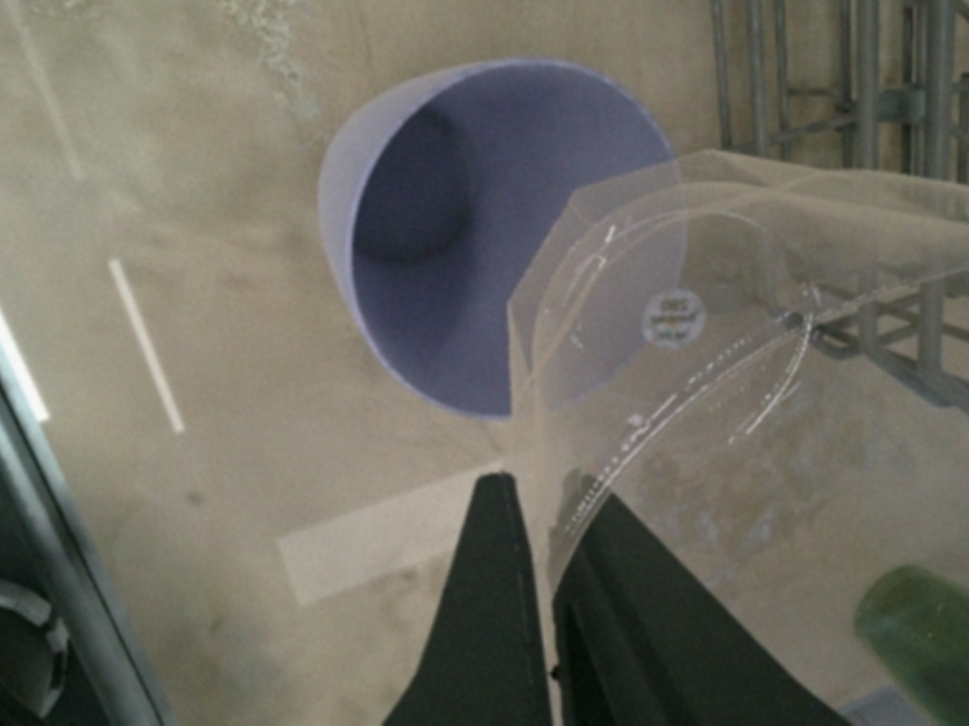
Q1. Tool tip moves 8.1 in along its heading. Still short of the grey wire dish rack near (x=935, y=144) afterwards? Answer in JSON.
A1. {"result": false}

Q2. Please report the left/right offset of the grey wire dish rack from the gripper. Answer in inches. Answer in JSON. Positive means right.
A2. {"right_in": 3.8}

